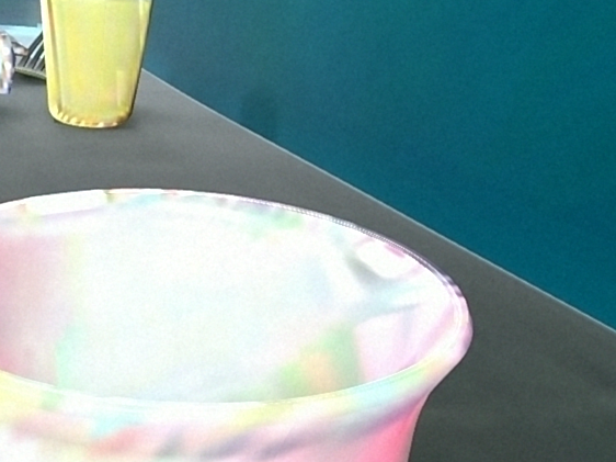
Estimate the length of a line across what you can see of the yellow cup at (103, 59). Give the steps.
Physical span ~ 6.4 cm
Opposite edges: (44, 54), (142, 63)
Span in the image = sqrt((142 - 44)**2 + (63 - 54)**2) = 98 px
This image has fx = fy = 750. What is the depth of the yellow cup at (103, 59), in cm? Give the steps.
Distance from the camera = focal length * physical span / span in the image = 750 * 6.4 / 98 = 49.0 cm
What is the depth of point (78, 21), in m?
0.472
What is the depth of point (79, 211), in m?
0.127
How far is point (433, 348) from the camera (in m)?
0.090
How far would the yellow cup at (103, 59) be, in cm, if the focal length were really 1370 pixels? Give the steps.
Distance from the camera = focal length * physical span / span in the image = 1370 * 6.4 / 98 = 89.5 cm
